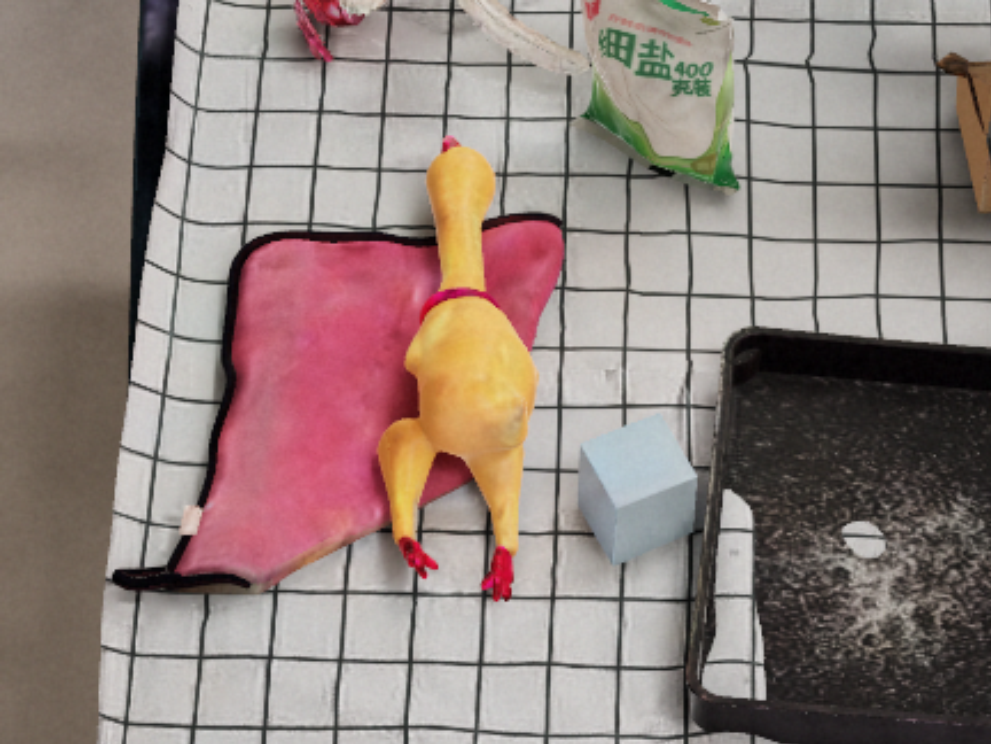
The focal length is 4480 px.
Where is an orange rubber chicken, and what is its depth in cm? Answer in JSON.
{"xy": [469, 366], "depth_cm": 252.3}
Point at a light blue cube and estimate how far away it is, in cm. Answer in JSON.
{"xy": [622, 483], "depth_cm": 250.2}
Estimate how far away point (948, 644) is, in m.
2.492
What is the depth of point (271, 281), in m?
2.649
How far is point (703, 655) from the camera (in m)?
2.478
